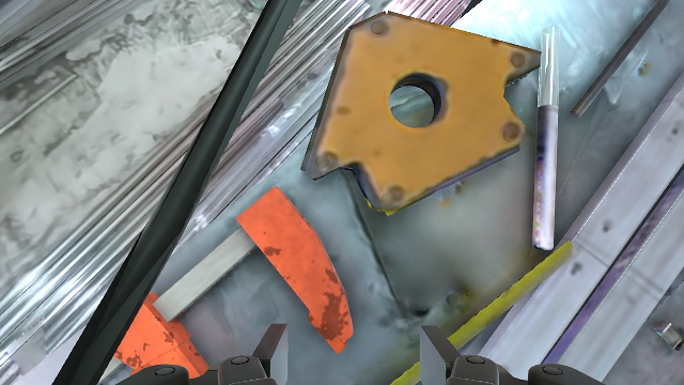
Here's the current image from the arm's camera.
Tell me by how much the spot at pixel (161, 154) is farther from the camera than the long yellow strip located at (529, 283). Reply in plain English. Depth difference is 849 millimetres.
The yellow-orange welding magnet located at (378, 151) and the spot at pixel (35, 109): which is further from the camera? Reply in plain English. The spot at pixel (35, 109) is more distant.
Which has the lower depth value, the spot at pixel (24, 329) or the spot at pixel (413, 160)? Reply in plain English. I'd say the spot at pixel (413, 160).
Estimate depth: the orange bar clamp located at (150, 343). Reply in plain English. 197 millimetres.
Tell me how far into the scene the thin metal rod located at (623, 55) sits, measured from the camera. Reply in plain English. Roughly 221 millimetres.
